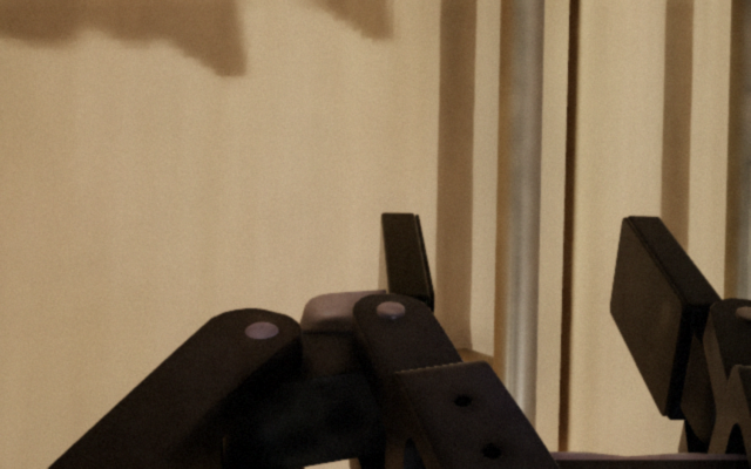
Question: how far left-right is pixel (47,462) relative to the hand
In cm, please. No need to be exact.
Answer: left by 11 cm

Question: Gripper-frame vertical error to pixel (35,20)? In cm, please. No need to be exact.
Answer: up by 3 cm

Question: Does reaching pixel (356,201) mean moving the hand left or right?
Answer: left

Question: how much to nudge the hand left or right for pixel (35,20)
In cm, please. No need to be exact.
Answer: left by 11 cm

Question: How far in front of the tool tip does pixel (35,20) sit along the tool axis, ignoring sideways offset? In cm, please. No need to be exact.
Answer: 7 cm

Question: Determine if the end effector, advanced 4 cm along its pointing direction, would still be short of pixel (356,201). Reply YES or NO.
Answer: YES

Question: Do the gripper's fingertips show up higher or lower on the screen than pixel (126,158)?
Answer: lower

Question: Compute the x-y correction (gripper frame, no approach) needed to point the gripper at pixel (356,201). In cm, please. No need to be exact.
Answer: left by 3 cm, then down by 2 cm

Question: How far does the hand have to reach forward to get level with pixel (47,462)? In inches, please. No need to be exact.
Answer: 1 in

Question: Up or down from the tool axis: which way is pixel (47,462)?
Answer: down

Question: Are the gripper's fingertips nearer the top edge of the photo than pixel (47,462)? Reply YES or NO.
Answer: YES

